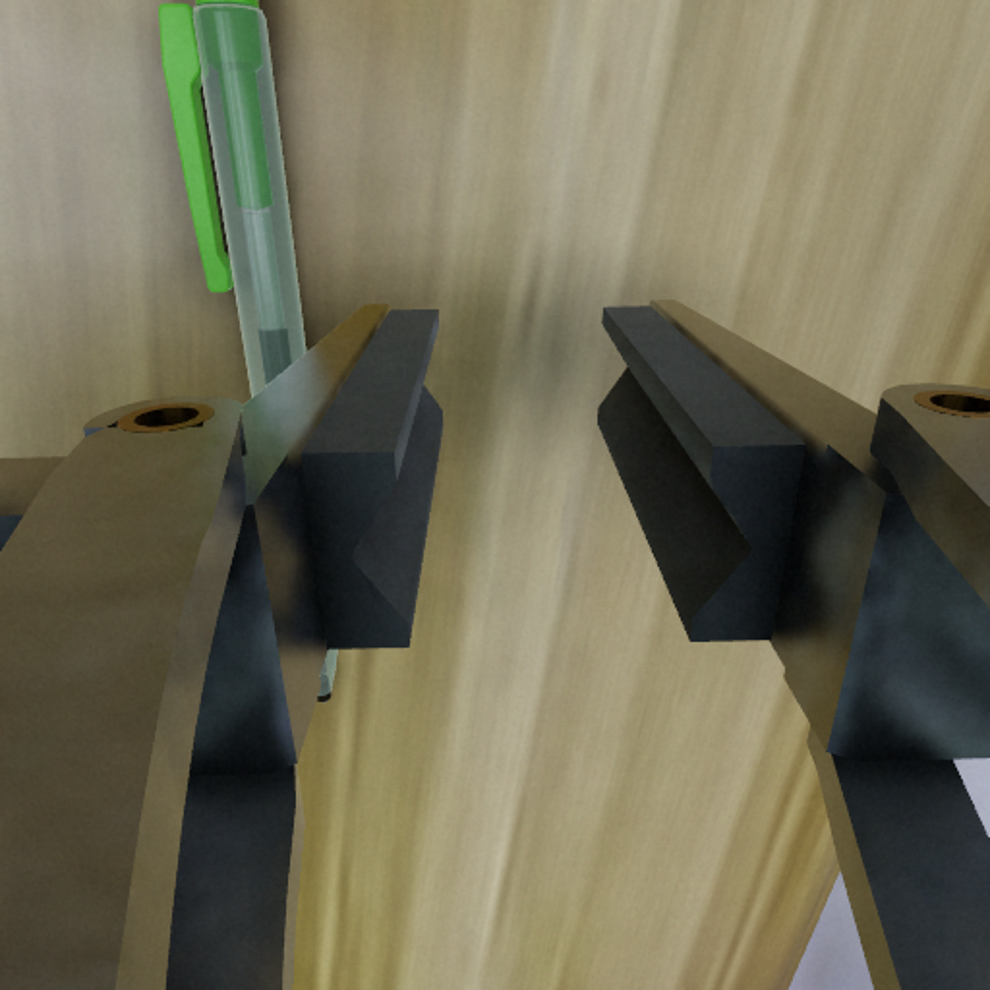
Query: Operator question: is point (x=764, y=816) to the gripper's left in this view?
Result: No.
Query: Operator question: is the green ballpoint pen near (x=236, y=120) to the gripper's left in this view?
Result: Yes.
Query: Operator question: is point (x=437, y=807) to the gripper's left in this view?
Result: Yes.
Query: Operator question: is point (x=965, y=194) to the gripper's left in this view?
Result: No.
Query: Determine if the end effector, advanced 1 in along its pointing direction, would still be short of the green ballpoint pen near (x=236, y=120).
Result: No.
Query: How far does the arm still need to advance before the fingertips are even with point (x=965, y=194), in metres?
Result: Roughly 0.063 m.
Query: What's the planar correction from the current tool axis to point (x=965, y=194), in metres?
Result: Right: 0.104 m, up: 0.023 m.
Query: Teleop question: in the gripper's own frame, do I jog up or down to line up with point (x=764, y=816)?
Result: Down.
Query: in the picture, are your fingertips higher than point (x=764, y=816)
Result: Yes.
